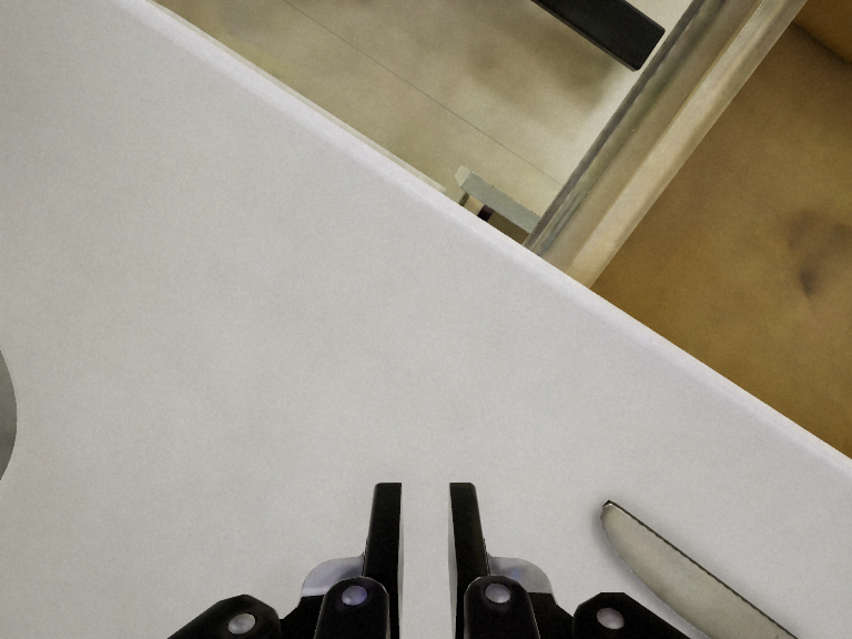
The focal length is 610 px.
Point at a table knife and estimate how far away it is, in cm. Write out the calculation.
Pixel: (656, 568)
Endpoints: (671, 610), (703, 568)
Span in the image = √((703 - 671)² + (610 - 568)²) = 53 px
Physical span ≈ 1.8 cm
Depth = focal length × physical span / span in the image = 610 × 1.8 / 53 = 20.7 cm
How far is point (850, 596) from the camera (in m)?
0.206
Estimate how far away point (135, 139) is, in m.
0.174
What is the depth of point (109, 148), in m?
0.175
